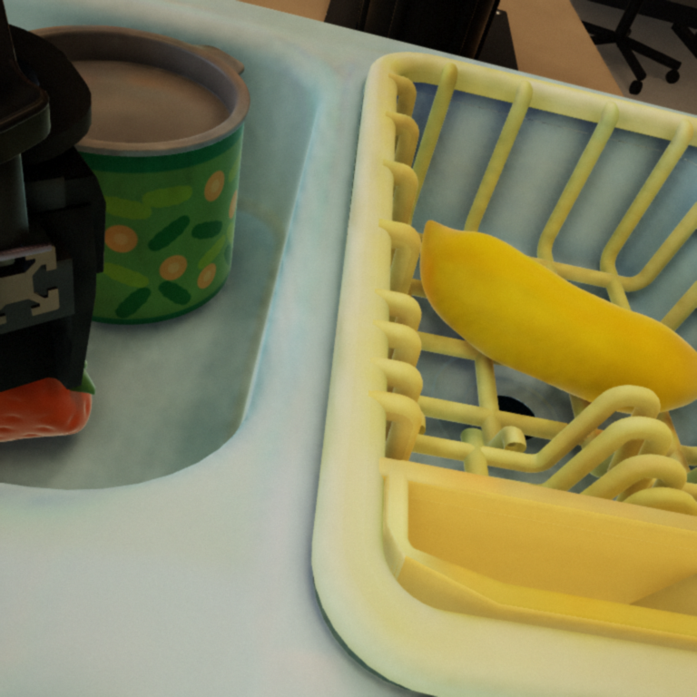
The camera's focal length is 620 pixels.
[request] Along the camera's depth axis, how much farther is the yellow banana near (595, 346) than the yellow dish rack near (411, 604)?
[reply] ~3.2 inches
[request] How far away does the point at (443, 145) sit from the point where this was shot?
[reply] ~8.3 inches
[request] How far into the scene is the point at (226, 446), counting from the camera?
[reply] ~3.6 inches
[request] Need depth of the point at (648, 130) from the camera.
[reply] ~7.8 inches
[request] If I'm looking through this camera, how far away is the point at (327, 545)?
[reply] ~3.0 inches
[request] How far is the point at (29, 618) from where the picture was taken?
[reply] ~2.7 inches
